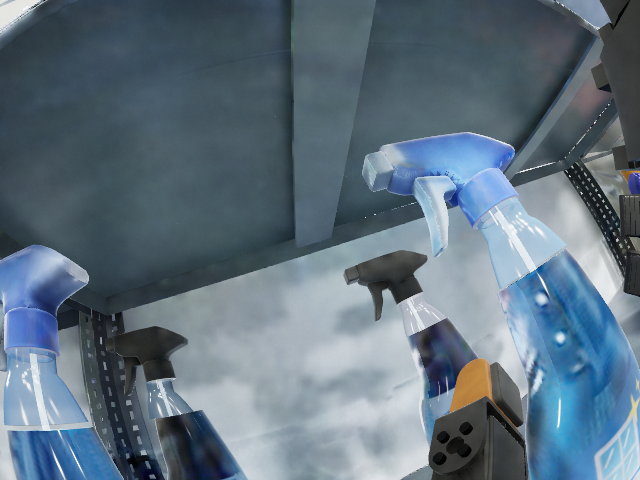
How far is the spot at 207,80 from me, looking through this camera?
Approximately 17.0 centimetres.

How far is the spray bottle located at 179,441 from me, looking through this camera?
Approximately 17.9 centimetres.

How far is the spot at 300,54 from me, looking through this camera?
Approximately 16.4 centimetres.

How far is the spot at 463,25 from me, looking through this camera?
Approximately 18.3 centimetres.

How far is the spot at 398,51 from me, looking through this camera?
Approximately 19.9 centimetres.

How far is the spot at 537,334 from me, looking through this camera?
Approximately 9.2 centimetres.

